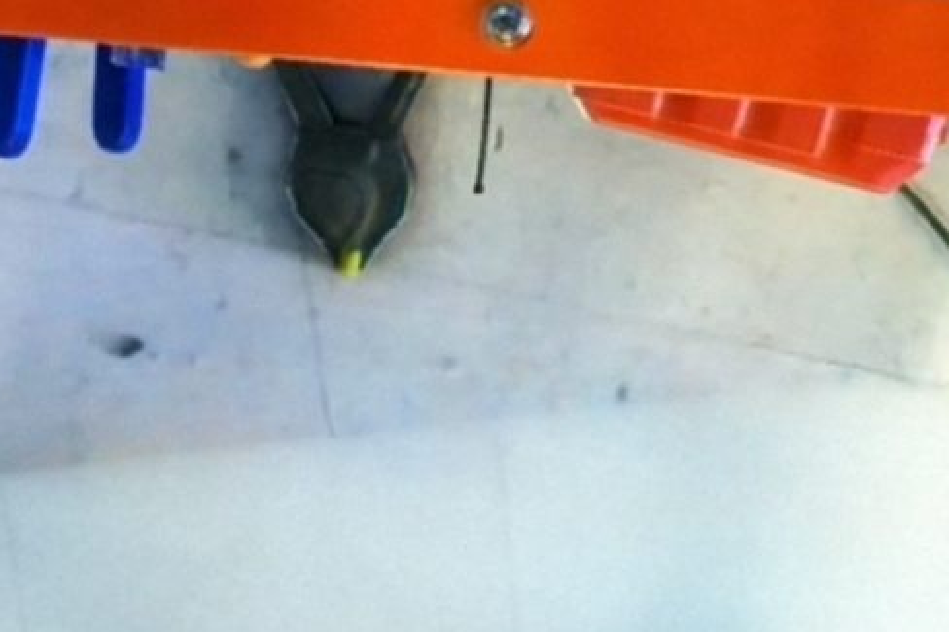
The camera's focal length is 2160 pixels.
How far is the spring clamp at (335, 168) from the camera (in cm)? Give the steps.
Actual span ≈ 7.3 cm
Edge pixels: (288, 164), (412, 175)
Apparent span = √((412 − 288)² + (175 − 164)²) = 124 px
Distance from the camera = focal length × actual span / apparent span = 2160 × 7.3 / 124 = 127.2 cm
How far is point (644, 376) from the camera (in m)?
1.316
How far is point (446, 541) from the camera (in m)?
1.339
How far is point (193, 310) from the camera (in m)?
1.303
